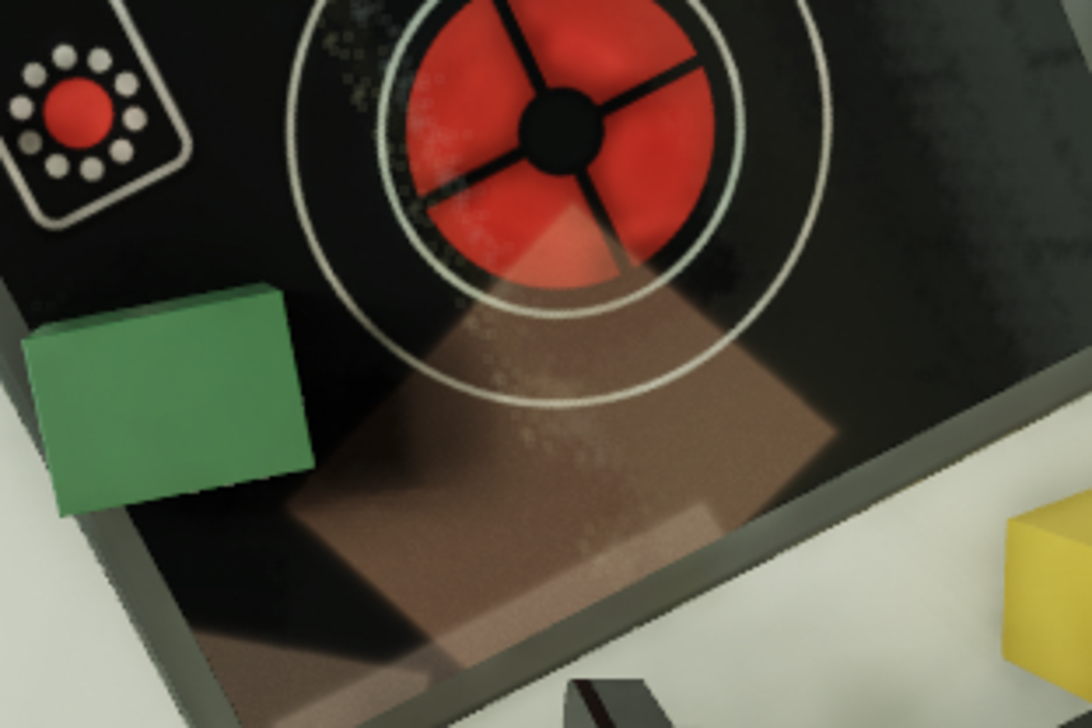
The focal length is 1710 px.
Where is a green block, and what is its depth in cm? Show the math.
Pixel: (190, 432)
Edge pixels: (39, 423), (296, 373)
Size in pixels = sqrt((296 - 39)**2 + (423 - 373)**2) = 262 px
Physical size ~ 3.7 cm
Depth = focal length * physical size / size in pixels = 1710 * 3.7 / 262 = 24.1 cm
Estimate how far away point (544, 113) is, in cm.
27.9
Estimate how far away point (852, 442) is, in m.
0.291
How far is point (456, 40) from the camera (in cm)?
27.6
